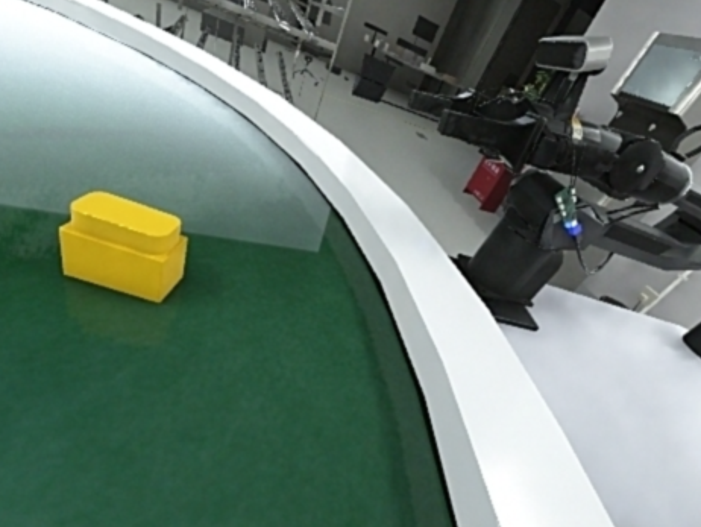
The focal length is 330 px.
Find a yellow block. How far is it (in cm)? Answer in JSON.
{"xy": [113, 251], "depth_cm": 21.2}
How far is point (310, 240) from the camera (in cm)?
36.6
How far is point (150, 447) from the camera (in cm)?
16.9
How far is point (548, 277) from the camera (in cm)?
43.1
